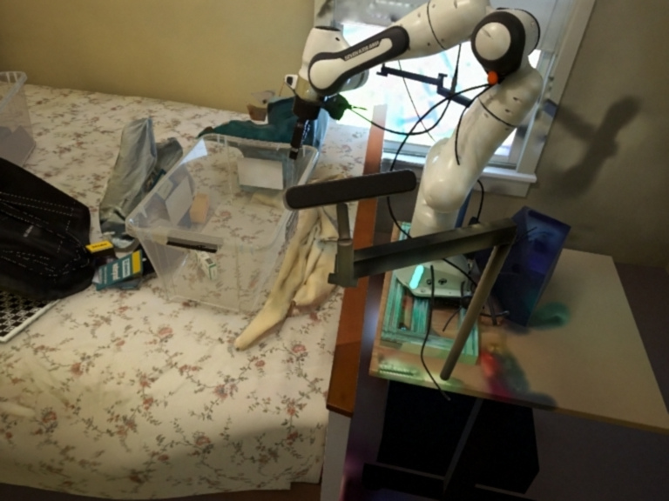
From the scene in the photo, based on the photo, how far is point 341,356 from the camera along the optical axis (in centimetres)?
117.0

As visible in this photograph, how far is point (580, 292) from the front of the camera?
154.1 cm

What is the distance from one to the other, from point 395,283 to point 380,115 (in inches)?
37.40

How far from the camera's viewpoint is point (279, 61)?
7.856 feet

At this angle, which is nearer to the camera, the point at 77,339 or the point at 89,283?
the point at 77,339

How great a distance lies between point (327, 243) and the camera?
1591 mm

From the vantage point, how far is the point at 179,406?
3.921 feet

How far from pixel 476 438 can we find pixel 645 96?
1.771m

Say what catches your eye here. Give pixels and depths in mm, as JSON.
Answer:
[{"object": "clear plastic bin", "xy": [177, 203], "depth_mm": 1529}]

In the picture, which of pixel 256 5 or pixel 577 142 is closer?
pixel 256 5

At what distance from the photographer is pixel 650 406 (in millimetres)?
1240

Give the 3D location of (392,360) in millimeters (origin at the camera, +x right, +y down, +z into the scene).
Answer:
(146, 277, 1296)

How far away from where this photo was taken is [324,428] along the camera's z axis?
3.964 ft

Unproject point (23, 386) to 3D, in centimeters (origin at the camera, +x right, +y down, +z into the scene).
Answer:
(-73.1, 32.0, 120.9)

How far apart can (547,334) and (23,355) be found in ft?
4.424

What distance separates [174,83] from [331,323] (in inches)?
66.45

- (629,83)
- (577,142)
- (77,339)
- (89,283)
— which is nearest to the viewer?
(77,339)

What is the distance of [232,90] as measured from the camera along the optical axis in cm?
251.2
